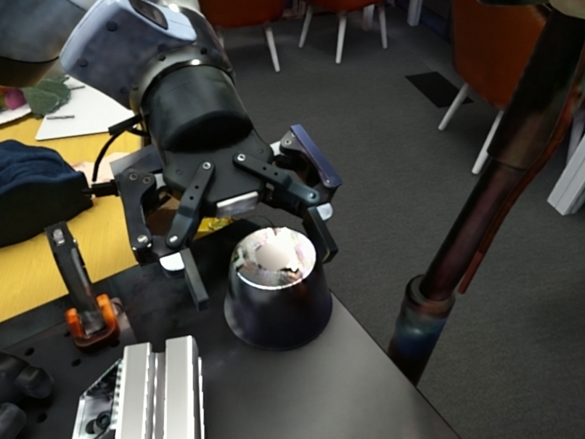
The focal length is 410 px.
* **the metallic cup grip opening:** 0.07 m
